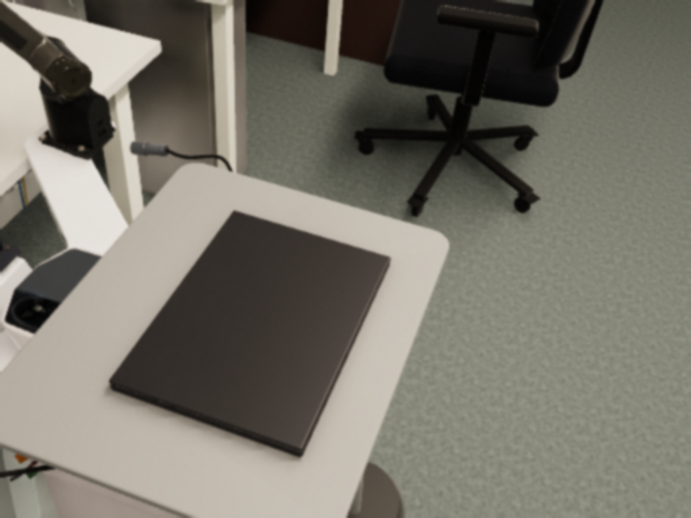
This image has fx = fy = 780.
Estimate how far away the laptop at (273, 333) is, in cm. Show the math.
Real size ≈ 23.2 cm
Opposite edges: (175, 289), (343, 366)
Apparent size = √((343 − 175)² + (366 − 289)²) = 185 px
Distance = focal length × real size ÷ apparent size = 780 × 23.2 ÷ 185 = 97.8 cm
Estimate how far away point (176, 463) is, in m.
0.812
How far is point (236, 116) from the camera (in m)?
2.283
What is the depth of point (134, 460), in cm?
81.0
